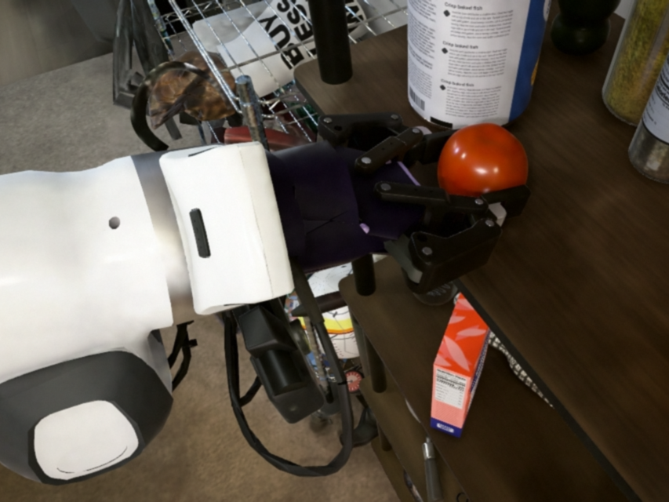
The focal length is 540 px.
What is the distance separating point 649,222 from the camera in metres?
0.346

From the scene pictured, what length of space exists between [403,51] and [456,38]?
142mm

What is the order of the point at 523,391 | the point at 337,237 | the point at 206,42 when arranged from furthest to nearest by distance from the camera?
the point at 206,42
the point at 523,391
the point at 337,237

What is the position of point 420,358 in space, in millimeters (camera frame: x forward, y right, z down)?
(680, 110, 137)

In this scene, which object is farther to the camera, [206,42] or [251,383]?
[251,383]

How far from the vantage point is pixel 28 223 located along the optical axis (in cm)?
22.3

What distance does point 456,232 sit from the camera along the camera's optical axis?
32.6 cm

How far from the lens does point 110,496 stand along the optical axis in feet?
4.426

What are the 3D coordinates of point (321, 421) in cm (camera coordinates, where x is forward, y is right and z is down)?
(138.0, -3.1, 43.6)

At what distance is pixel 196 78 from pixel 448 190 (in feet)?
2.969

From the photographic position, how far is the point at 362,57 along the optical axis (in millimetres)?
491

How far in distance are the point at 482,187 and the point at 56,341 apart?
0.801 feet

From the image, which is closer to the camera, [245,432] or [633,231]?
[245,432]

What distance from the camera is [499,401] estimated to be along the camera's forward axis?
0.634 metres

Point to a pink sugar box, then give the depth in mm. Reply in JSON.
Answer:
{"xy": [461, 354], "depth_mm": 499}

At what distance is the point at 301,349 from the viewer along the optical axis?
0.330 metres

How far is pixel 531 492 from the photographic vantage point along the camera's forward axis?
1.872ft

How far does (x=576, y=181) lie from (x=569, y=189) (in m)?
0.010
